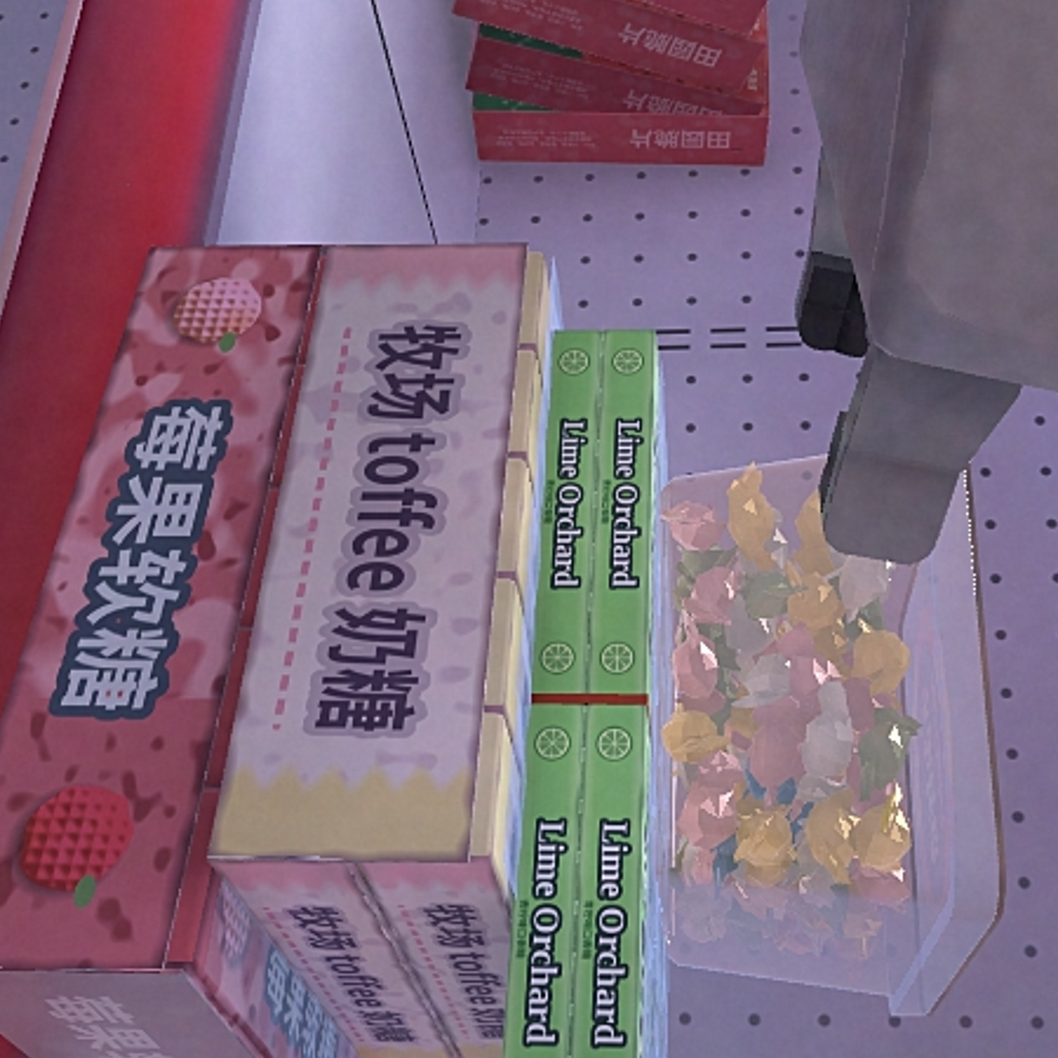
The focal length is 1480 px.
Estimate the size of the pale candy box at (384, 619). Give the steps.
Real span ≈ 14.9 cm
Endpoints: (347, 1039), (418, 244)
Apparent span = √((418 - 347)² + (1039 - 244)²) = 798 px
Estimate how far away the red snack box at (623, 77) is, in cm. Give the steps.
Real span ≈ 13.4 cm
Endpoints: (468, 61), (763, 92)
Apparent span = √((763 - 468)² + (92 - 61)²) = 297 px
Depth = focal length · real span / apparent span = 1480 · 13.4 / 297 = 66.8 cm
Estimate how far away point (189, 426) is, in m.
0.268
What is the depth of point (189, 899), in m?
0.216
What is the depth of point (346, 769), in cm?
22.0
